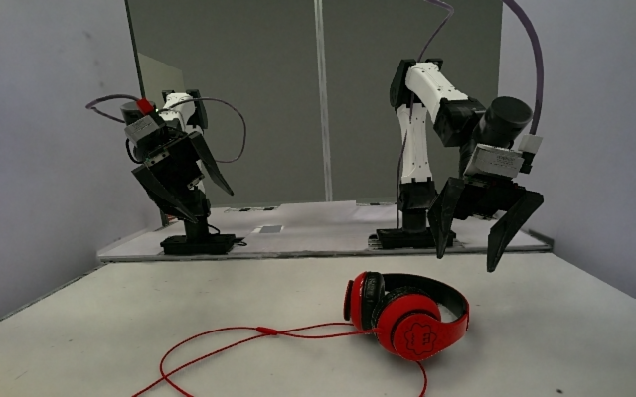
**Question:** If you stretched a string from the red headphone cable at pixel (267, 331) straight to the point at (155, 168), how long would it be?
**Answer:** approx 334 millimetres

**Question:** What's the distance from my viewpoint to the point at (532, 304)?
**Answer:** It's 478 millimetres away.

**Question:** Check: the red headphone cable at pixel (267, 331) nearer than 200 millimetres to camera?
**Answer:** no

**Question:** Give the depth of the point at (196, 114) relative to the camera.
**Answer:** 833 millimetres, roughly.

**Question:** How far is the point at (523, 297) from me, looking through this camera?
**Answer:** Depth: 499 millimetres.

